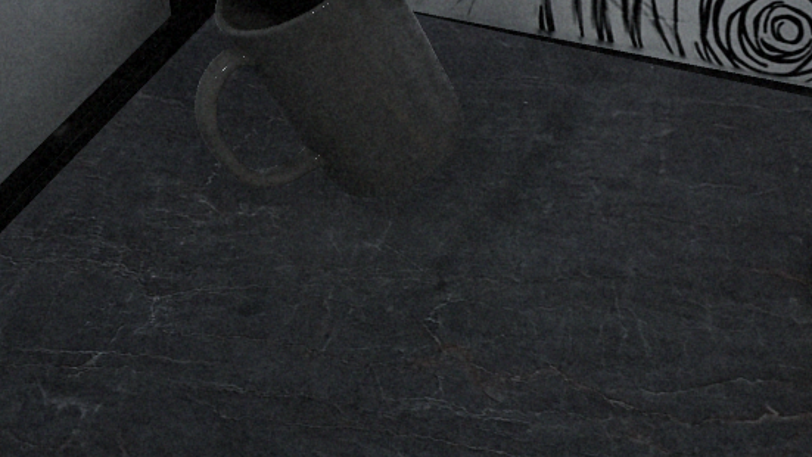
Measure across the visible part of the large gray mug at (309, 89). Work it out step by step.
True span ≈ 11.5 cm
Opposite edges: (200, 132), (430, 43)
Span in the image = √((430 − 200)² + (132 − 43)²) = 247 px
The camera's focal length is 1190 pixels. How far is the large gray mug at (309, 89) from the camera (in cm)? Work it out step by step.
Distance from the camera = focal length × true span / span in the image = 1190 × 11.5 / 247 = 55.4 cm
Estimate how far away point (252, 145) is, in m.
0.722
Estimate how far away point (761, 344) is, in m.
0.584
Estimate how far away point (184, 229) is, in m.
0.662
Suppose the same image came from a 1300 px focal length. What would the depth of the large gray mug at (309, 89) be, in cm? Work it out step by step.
Distance from the camera = focal length × true span / span in the image = 1300 × 11.5 / 247 = 60.5 cm
